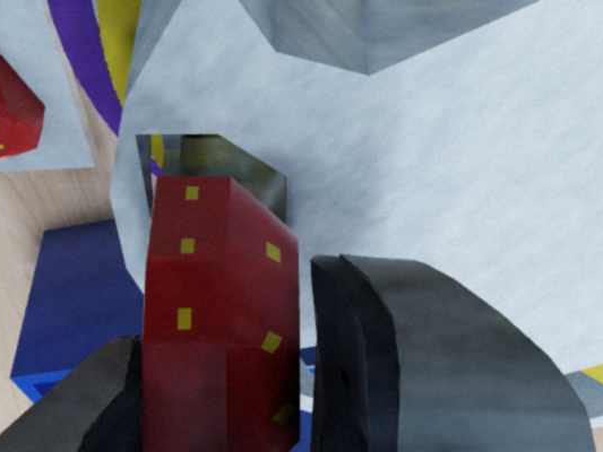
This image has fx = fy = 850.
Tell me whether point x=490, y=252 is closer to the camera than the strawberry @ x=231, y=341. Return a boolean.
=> False
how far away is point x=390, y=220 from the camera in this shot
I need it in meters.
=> 0.133 meters
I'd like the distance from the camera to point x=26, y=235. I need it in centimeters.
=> 35.2 centimeters
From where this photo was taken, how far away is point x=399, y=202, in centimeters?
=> 12.9 centimeters
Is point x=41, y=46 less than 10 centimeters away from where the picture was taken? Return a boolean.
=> False
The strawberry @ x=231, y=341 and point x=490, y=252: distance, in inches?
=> 2.2 inches
